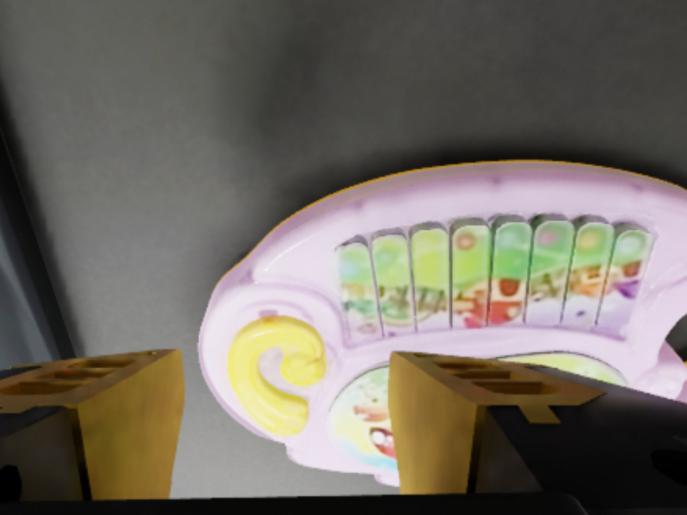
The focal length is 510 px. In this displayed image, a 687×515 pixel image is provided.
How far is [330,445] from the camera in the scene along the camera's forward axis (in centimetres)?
20.7

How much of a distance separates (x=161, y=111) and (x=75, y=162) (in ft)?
0.12

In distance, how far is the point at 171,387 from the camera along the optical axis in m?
0.11

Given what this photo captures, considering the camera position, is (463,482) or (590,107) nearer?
(463,482)

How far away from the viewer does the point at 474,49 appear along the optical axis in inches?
5.69

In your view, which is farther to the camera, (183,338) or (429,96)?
(183,338)

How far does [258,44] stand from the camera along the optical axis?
142 mm

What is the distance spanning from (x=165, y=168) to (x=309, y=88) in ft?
0.18

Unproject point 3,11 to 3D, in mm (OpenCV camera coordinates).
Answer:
(-95, -68, 133)

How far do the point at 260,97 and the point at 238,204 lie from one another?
39 mm

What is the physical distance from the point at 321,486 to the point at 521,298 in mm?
184

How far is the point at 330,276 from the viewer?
0.17 m

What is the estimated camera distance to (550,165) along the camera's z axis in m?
0.16

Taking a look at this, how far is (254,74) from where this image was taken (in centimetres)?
14.7

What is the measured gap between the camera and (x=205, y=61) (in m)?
0.14

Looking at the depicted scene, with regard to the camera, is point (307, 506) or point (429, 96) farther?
point (429, 96)

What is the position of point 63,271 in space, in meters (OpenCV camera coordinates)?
(-0.111, 0.005, 0.192)

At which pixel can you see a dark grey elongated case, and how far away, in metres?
[3, 285], 0.174 metres
